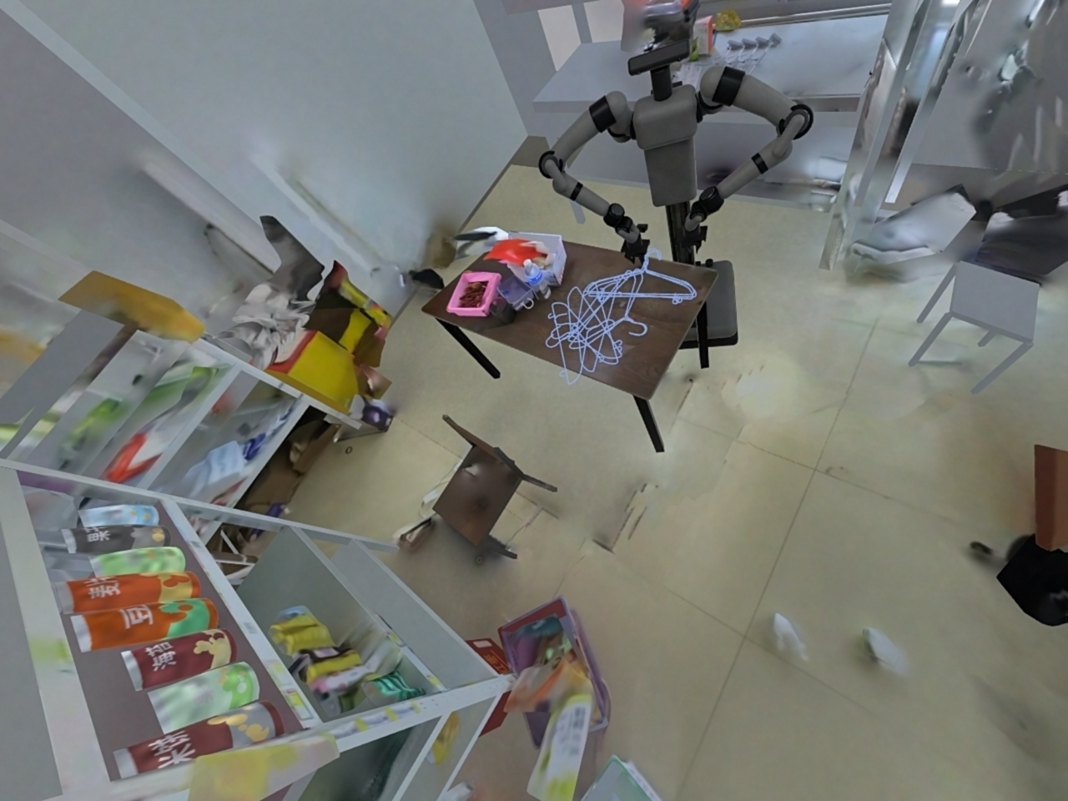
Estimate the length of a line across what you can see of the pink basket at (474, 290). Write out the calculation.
Physical size ≈ 22.9 cm
Edge pixels: (465, 315), (486, 272)
Apparent size = √((486 - 465)² + (315 - 272)²) = 48 px
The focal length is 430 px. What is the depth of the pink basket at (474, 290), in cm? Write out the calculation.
Distance from the camera = focal length · physical size / apparent size = 430 · 22.9 / 48 = 205.1 cm
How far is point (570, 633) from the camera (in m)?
2.03
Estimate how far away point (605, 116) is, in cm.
137.7
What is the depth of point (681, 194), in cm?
167.4
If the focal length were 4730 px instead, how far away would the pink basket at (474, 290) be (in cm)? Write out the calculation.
Distance from the camera = focal length · physical size / apparent size = 4730 · 22.9 / 48 = 2256.6 cm
